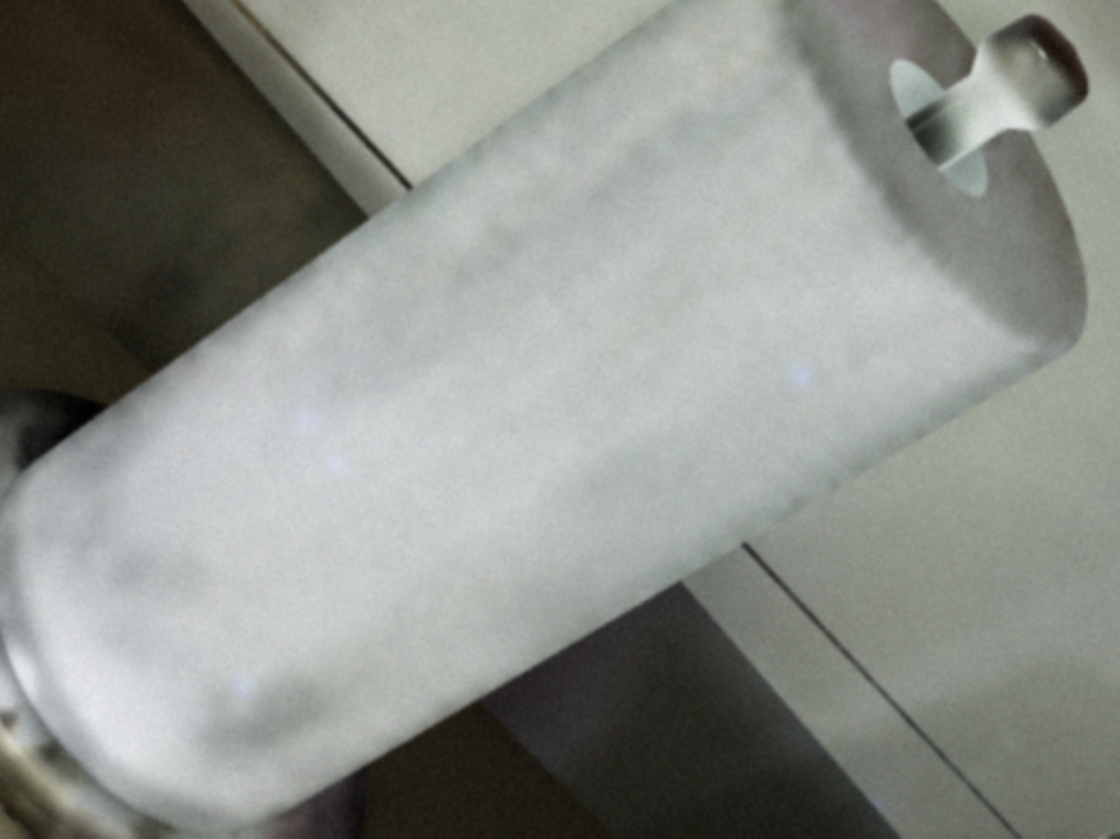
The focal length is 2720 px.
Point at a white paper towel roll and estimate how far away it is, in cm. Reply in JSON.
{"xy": [704, 198], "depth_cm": 64.7}
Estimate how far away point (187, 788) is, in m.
0.77
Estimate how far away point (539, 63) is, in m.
0.84
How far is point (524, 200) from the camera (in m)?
0.68
